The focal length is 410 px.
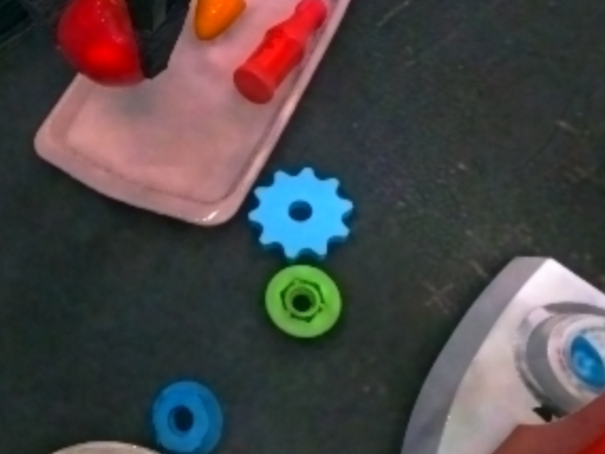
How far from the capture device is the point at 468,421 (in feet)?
0.581

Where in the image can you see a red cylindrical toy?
(274, 43)

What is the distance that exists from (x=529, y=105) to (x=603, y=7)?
0.278 ft

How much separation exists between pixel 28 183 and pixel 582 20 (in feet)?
1.159

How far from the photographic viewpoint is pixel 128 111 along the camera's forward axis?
250mm

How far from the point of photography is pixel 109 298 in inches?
8.01

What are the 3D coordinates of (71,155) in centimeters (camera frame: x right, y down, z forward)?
(-15.1, -4.4, 22.2)

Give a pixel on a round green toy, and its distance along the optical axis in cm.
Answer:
(281, 289), 20.1 cm

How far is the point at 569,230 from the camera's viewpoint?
241mm

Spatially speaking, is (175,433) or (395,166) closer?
(175,433)

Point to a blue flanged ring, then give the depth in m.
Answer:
[189, 446], 0.169 m

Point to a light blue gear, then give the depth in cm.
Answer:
[313,238], 21.7 cm

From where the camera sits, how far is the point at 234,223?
8.97 inches

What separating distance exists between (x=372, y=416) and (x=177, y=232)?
0.132 meters

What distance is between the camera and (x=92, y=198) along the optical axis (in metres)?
0.226

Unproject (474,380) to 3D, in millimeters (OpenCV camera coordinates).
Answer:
(57, 60, 183)

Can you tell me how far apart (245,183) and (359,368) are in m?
0.108

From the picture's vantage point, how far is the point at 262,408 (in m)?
0.192

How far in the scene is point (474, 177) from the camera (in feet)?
0.819
